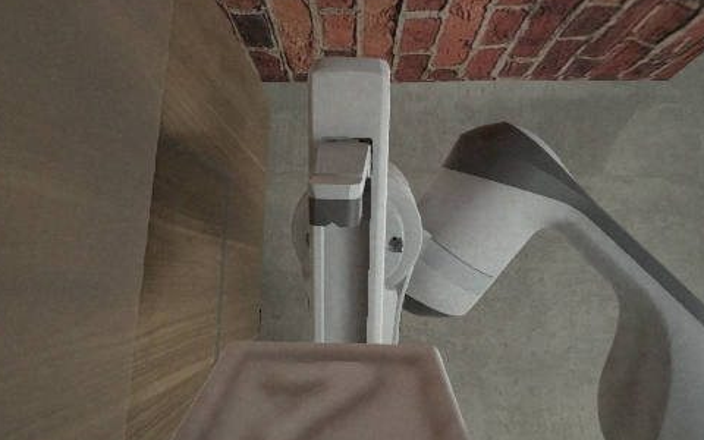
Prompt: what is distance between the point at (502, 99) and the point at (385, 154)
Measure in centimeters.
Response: 80.9

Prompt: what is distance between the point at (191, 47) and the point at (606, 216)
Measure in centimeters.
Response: 48.4

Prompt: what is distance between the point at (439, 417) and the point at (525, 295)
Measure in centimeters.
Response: 81.6

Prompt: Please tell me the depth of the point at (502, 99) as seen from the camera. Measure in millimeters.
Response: 868

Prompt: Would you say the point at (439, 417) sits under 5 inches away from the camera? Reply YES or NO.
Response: YES.

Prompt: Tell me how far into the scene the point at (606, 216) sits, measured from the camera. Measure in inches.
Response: 11.3

